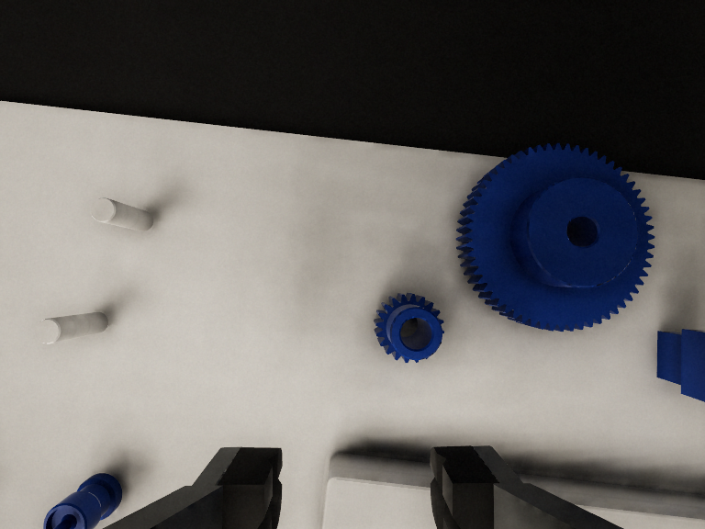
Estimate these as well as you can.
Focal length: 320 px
depth at the large blue toothed disc @ 529,248 = 0.095 meters.
the small blue gear @ 426,336 / the spot at pixel 218,253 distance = 0.078 meters.
depth at the small blue gear @ 426,336 = 0.099 meters.
depth to the spot at pixel 502,276 = 0.105 meters.
the spot at pixel 218,253 camera distance = 0.115 meters.
